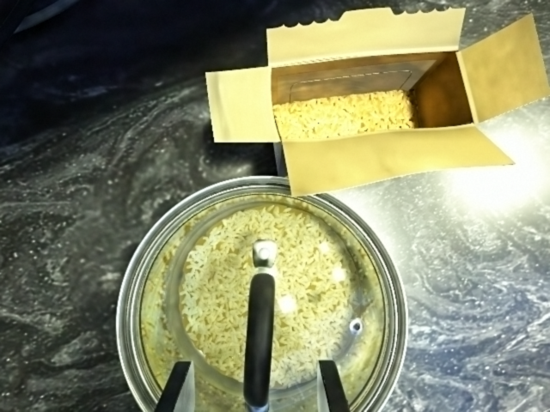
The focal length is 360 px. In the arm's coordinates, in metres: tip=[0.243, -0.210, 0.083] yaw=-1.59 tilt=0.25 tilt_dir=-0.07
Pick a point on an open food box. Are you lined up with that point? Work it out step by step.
Open food box: pixel (367, 50)
Where the gripper would land: (258, 362)
Offset right in the picture ≈ 0.059 m
Offset up in the picture ≈ 0.160 m
Picture right, in the arm's axes = (cos(yaw), sin(yaw)) = (cos(-1.59), sin(-1.59)) = (-0.019, -1.000)
Picture up, in the arm's axes = (-sin(yaw), cos(yaw)) = (1.000, -0.019)
Move = offset right * picture right + offset up * picture up = 0.059 * (-0.019, -1.000) + 0.160 * (1.000, -0.019) = (0.159, -0.062) m
New position = tip + move = (0.243, -0.210) + (0.159, -0.062) = (0.402, -0.272) m
Distance to move = sqrt(0.159^2 + (-0.062)^2) = 0.171 m
Lined up (within 0.02 m)? 0.171 >= 0.02, so no
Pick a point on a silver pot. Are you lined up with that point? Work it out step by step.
Silver pot: pixel (211, 189)
Where the gripper would land: (258, 362)
Offset right in the picture ≈ -0.031 m
Offset up in the picture ≈ 0.085 m
Picture right, in the arm's axes = (cos(yaw), sin(yaw)) = (cos(-1.59), sin(-1.59)) = (-0.019, -1.000)
Picture up, in the arm's axes = (-sin(yaw), cos(yaw)) = (1.000, -0.019)
Move = offset right * picture right + offset up * picture up = -0.031 * (-0.019, -1.000) + 0.085 * (1.000, -0.019) = (0.086, 0.029) m
New position = tip + move = (0.243, -0.210) + (0.086, 0.029) = (0.329, -0.181) m
Distance to move = sqrt(0.086^2 + 0.029^2) = 0.091 m
Lined up (within 0.02 m)? 0.091 >= 0.02, so no
